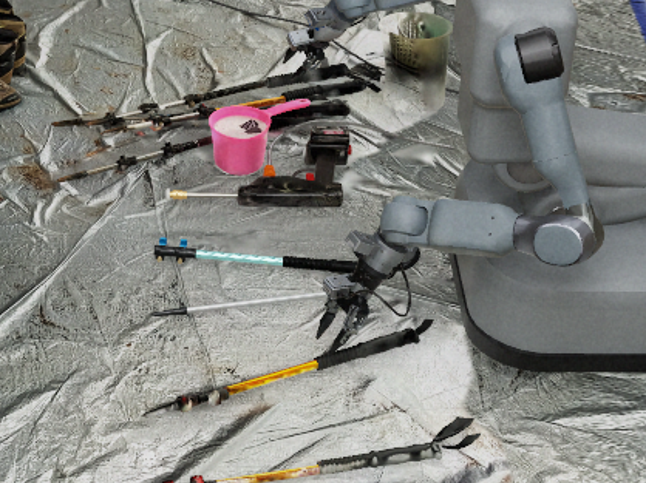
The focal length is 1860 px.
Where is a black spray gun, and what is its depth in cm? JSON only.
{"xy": [316, 192], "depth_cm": 426.6}
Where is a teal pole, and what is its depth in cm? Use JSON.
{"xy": [180, 255], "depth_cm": 403.3}
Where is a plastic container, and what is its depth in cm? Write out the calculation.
Location: (416, 45)
Edges: (415, 12), (415, 113)
Apparent size = 113 - 12 = 101 px
Real size ≈ 26.0 cm
Distance = focal length * real size / apparent size = 1860 * 26.0 / 101 = 478.8 cm
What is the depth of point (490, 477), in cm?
352.3
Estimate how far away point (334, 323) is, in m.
3.904
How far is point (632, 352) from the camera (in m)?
3.754
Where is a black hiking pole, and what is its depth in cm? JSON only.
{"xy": [317, 74], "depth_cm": 477.7}
